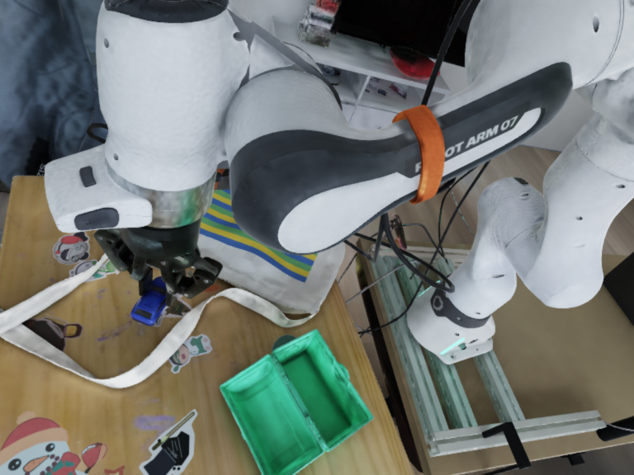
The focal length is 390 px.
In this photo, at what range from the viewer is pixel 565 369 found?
3.368ft

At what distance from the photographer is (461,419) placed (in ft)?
2.62

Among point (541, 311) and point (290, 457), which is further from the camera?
point (541, 311)

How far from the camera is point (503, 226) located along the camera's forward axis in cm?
67.0

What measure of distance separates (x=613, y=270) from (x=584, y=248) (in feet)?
3.03

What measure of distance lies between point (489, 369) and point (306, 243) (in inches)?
32.34

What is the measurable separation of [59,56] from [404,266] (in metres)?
0.86

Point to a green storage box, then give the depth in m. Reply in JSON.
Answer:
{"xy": [286, 423], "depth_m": 0.508}

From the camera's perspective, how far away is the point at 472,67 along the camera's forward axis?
31.4 cm

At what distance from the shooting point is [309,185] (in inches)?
8.99

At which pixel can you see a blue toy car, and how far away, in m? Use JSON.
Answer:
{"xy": [157, 300], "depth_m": 0.469}

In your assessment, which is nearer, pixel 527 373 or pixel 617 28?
pixel 617 28

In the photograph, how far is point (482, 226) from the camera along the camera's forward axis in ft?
2.34

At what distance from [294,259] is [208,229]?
16.0cm

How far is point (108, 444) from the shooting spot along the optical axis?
448 mm

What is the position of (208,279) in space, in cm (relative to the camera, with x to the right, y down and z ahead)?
(-11.6, 4.4, 41.2)

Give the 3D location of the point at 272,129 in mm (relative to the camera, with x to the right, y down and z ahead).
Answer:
(-28, -69, 245)

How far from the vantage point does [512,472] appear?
1.59 metres
